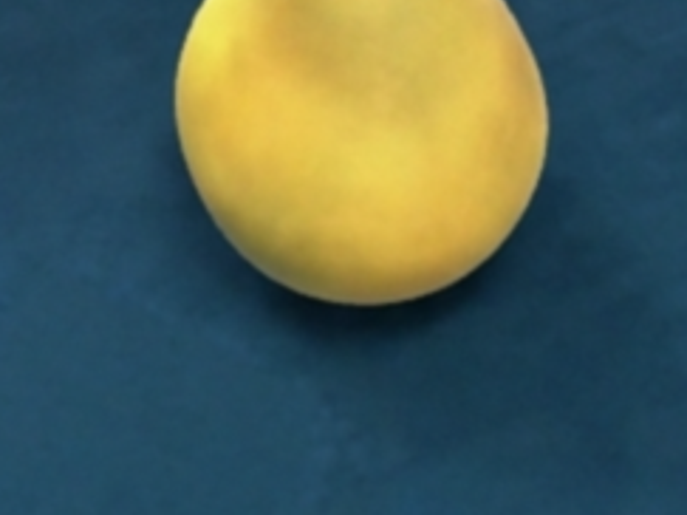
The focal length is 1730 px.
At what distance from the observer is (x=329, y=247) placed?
314mm

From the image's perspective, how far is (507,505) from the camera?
332mm

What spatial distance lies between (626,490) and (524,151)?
6.9 cm

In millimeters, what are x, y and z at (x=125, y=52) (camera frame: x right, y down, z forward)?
(-51, -48, 403)

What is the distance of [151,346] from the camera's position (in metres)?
0.35

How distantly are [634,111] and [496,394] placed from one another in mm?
86

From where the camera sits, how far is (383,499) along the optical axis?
0.33m

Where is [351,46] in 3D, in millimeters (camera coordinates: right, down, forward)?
(1, -35, 290)

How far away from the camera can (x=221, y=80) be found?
30.8 centimetres

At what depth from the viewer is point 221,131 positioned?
31.1cm

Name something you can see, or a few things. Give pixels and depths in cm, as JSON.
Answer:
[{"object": "yellow pear-shaped toy", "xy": [346, 24], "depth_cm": 28.7}]

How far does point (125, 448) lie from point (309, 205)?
0.07m

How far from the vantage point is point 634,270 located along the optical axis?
36.8 cm

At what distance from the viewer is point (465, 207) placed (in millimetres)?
314

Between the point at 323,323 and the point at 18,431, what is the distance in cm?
6.6
